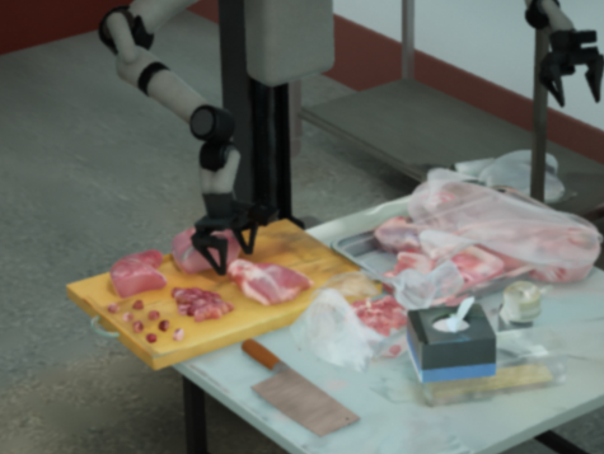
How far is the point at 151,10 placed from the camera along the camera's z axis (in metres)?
3.531

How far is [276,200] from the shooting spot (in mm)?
4046

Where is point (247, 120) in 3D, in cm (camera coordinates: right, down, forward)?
(-11.3, -22.0, 394.8)

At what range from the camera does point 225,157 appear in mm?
3401

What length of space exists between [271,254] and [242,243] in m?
0.082

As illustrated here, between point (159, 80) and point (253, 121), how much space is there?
0.517 metres

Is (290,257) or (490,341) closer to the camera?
(490,341)

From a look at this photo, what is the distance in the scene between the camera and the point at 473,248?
3.493 metres

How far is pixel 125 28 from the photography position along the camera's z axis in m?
3.504

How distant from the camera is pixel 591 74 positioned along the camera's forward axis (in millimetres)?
3691

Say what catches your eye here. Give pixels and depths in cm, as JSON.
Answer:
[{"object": "clear plastic bag", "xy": [516, 238], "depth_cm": 340.8}, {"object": "steel cleaver", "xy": [284, 394], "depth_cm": 315.2}, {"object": "black tissue box", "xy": [455, 352], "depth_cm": 304.0}]

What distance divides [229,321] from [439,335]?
0.454 m

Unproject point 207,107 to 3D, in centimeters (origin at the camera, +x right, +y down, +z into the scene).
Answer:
(-16.7, -21.2, 339.1)

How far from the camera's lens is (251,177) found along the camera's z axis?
13.135 feet

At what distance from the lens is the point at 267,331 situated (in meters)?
3.352

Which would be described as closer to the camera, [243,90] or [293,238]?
[293,238]

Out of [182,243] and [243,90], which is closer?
[182,243]

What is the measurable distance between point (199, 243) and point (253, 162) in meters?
0.610
